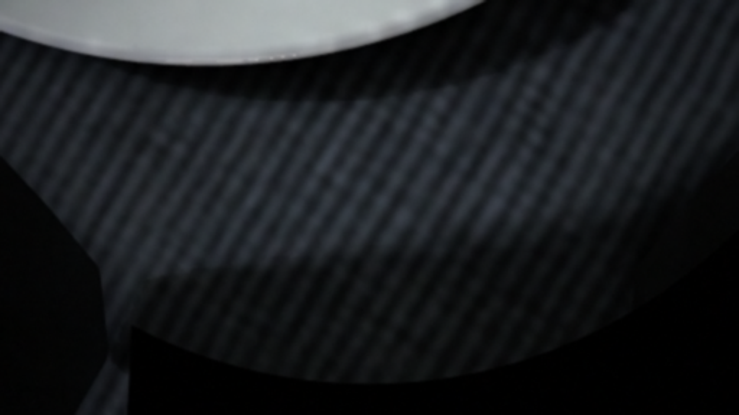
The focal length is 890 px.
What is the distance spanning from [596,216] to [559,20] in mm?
25

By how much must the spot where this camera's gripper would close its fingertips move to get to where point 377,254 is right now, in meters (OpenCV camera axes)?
(0.001, -0.006, 0.004)

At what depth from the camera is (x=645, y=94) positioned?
109 millimetres

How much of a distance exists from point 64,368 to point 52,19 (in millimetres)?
39

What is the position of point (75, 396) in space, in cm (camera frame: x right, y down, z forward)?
(-3.1, 2.0, 9.4)

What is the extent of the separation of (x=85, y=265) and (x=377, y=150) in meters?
0.04

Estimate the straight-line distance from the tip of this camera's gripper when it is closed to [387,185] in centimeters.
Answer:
1.5

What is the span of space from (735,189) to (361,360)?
0.161ft

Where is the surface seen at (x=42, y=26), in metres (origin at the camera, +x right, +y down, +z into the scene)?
(-0.037, -0.020, 0.099)

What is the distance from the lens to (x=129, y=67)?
0.364 ft

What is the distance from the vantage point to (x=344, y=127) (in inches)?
4.30

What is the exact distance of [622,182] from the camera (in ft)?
0.35

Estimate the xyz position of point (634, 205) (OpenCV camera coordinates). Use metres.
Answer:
(0.032, 0.000, 0.107)

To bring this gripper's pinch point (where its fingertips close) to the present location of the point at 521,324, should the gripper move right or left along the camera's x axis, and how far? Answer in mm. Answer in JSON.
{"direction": "right", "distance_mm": 19}

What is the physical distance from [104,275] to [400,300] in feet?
0.12

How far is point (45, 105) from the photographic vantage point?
4.38 inches

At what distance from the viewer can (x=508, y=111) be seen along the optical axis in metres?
0.11

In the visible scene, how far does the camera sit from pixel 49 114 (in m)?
0.11

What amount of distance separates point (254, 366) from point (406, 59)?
0.04m

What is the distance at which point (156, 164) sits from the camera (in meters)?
0.11

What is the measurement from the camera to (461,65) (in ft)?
0.36
